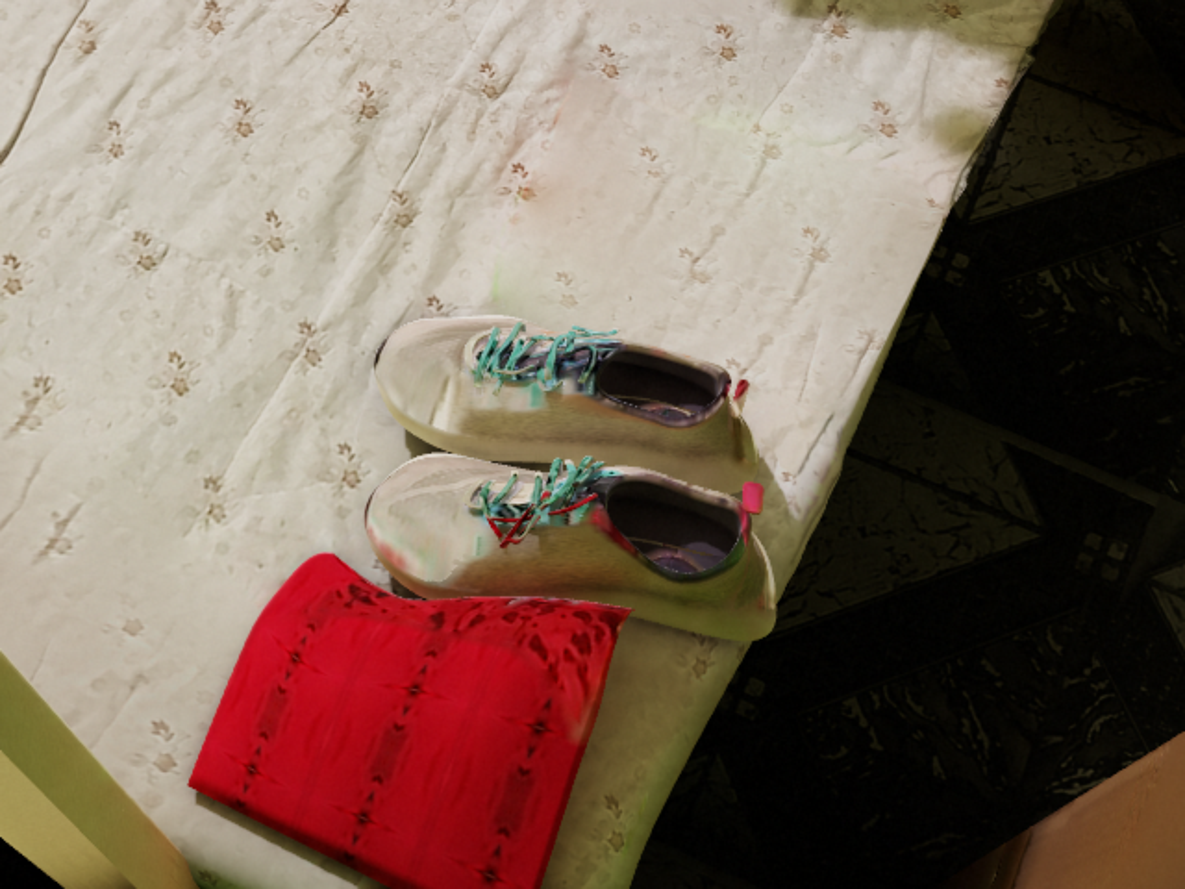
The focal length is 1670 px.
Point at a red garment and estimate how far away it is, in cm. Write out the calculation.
Pixel: (350, 712)
Edges: (238, 656), (577, 770)
Span in the image = sqrt((577 - 238)^2 + (770 - 656)^2) = 358 px
Physical span: about 26.6 cm
Distance = focal length * physical span / span in the image = 1670 * 26.6 / 358 = 124.1 cm
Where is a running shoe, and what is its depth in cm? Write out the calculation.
Pixel: (474, 528)
Edges: (364, 508), (769, 562)
Span in the image = sqrt((769 - 364)^2 + (562 - 508)^2) = 409 px
Physical span: about 30.1 cm
Distance = focal length * physical span / span in the image = 1670 * 30.1 / 409 = 122.9 cm
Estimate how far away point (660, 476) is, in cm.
122.1
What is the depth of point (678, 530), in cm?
124.0
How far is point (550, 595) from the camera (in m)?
1.228
